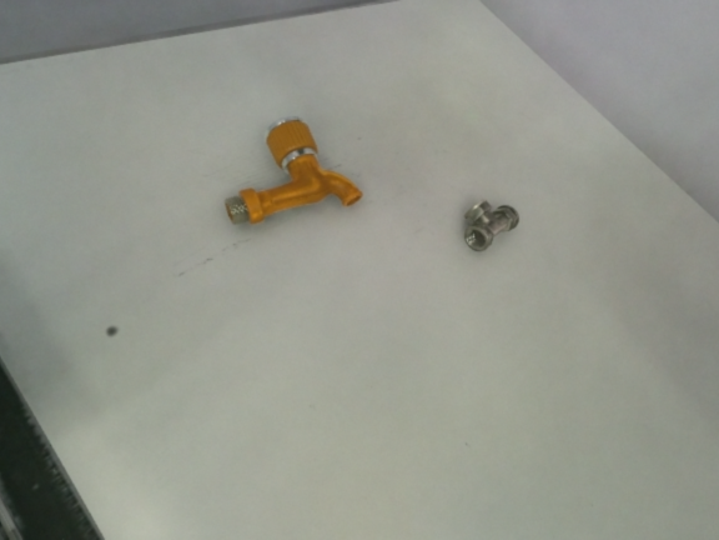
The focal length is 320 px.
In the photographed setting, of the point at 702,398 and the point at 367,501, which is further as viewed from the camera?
the point at 702,398

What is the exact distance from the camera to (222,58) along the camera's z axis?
1.065 ft

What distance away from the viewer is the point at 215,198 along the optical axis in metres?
0.259

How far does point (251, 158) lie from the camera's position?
0.930 feet

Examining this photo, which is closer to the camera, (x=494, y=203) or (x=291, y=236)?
(x=291, y=236)

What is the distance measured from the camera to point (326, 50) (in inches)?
14.63

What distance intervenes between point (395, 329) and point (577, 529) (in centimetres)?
19.0

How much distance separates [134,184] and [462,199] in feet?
0.942

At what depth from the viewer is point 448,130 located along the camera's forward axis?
1.209 feet

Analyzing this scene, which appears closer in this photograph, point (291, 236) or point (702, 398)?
point (291, 236)

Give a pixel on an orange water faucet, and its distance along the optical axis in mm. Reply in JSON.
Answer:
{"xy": [292, 136], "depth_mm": 256}

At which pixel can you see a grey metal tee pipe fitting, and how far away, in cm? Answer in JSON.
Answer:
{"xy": [481, 214], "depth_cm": 29.6}

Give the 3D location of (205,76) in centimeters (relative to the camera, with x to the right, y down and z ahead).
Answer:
(-14.4, -18.2, 30.9)

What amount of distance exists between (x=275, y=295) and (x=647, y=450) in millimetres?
334

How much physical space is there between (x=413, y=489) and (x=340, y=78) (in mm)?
391

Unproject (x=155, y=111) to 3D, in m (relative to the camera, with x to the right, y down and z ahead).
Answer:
(-0.171, -0.133, 0.279)

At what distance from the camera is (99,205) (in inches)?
9.22

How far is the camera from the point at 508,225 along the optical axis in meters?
0.304

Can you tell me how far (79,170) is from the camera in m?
0.241
